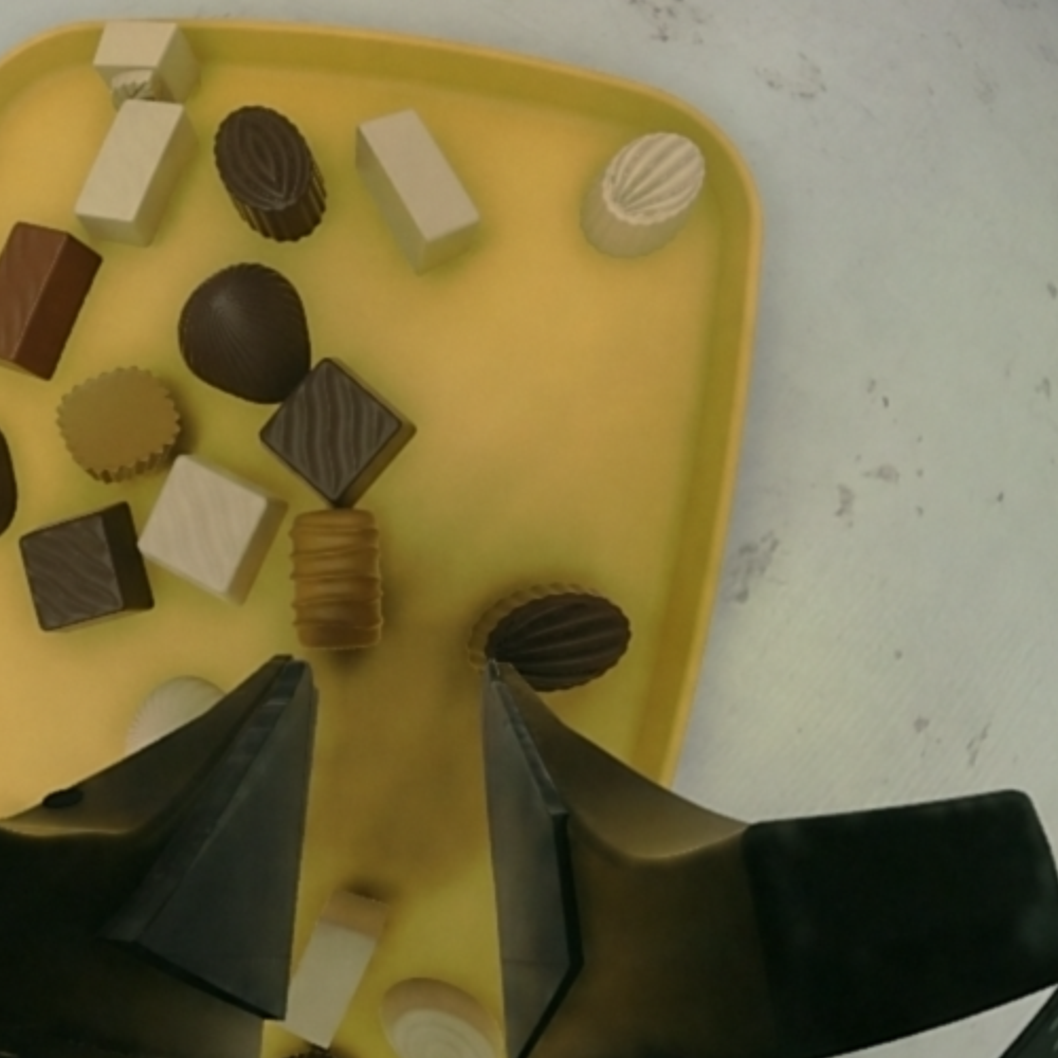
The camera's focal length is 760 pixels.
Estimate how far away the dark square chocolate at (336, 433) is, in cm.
17.0
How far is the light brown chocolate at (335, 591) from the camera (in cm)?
16.4
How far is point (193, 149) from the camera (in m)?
0.169
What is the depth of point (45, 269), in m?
0.153
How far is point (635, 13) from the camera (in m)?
0.171
